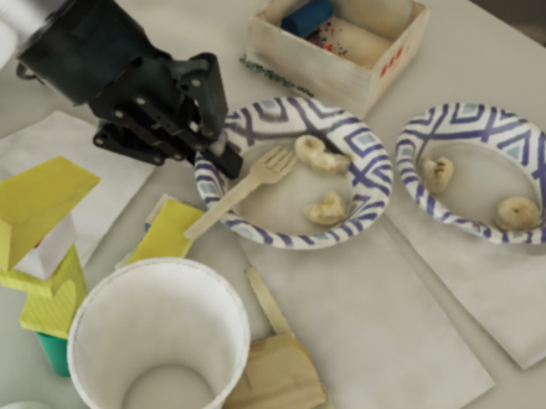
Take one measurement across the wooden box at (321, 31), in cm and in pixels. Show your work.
Actual size ≈ 15.8 cm
Edges: (260, 7), (406, 66)
Apparent size = √((406 - 260)² + (66 - 7)²) = 157 px
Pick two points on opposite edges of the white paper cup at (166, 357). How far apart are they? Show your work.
Actual size ≈ 8.6 cm
Edges: (77, 312), (230, 390)
Apparent size = √((230 - 77)² + (390 - 312)²) = 172 px
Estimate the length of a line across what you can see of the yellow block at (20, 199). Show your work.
Actual size ≈ 3.3 cm
Edges: (2, 181), (51, 230)
Apparent size = √((51 - 2)² + (230 - 181)²) = 69 px
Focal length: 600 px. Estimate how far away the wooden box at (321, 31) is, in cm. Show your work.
Distance = focal length · actual size / apparent size = 600 · 15.8 / 157 = 60.4 cm
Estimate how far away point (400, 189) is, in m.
0.51
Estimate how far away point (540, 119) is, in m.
0.58
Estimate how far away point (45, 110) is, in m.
0.55
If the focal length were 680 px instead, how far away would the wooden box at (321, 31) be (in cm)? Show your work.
Distance = focal length · actual size / apparent size = 680 · 15.8 / 157 = 68.4 cm
